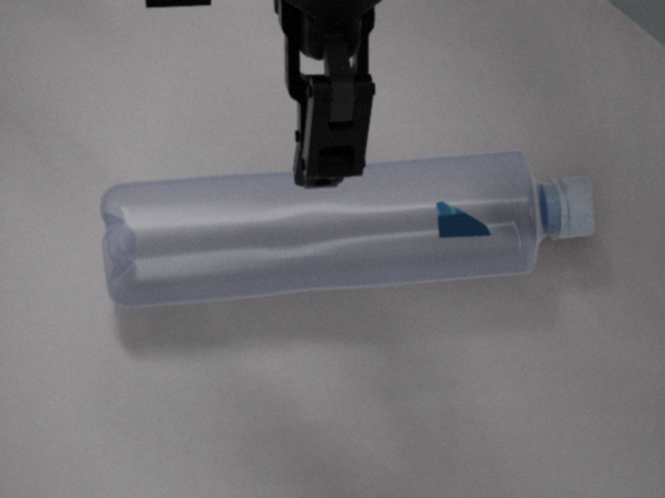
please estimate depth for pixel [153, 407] 105.9 cm from the camera.
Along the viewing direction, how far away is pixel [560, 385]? That's 106.5 cm.
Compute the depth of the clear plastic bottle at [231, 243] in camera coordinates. 103.8 cm, roughly.
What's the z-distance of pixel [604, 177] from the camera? I'd say 112.3 cm.
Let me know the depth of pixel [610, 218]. About 111.1 cm.
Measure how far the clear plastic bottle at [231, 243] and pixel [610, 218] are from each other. It's about 20.8 cm.
